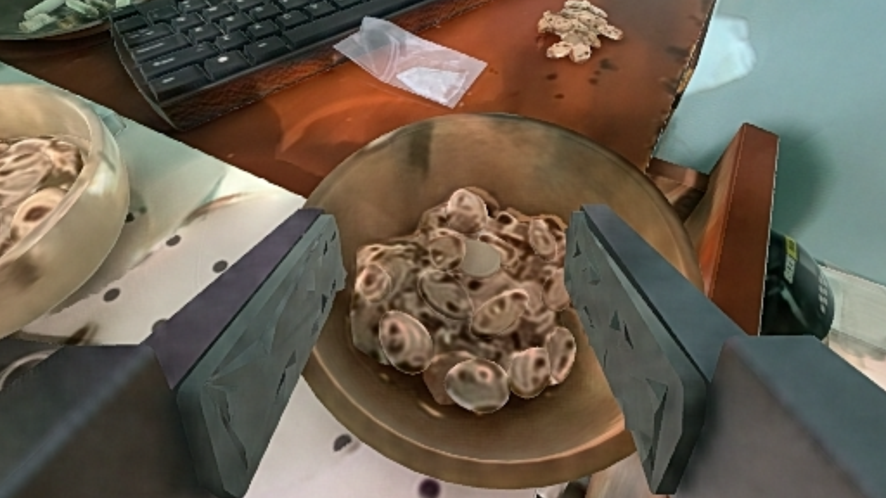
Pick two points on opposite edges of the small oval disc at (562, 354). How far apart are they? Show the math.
True size ≈ 1.4 cm
Edges: (562, 326), (562, 380)
Size in the image = 380 - 326 = 54 px
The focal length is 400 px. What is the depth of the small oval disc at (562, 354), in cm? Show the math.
Distance from the camera = focal length · true size / size in the image = 400 · 1.4 / 54 = 10.4 cm
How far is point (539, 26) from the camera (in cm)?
27.2
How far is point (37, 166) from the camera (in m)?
0.135
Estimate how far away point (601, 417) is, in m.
0.091
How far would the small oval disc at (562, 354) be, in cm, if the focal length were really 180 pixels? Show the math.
Distance from the camera = focal length · true size / size in the image = 180 · 1.4 / 54 = 4.7 cm
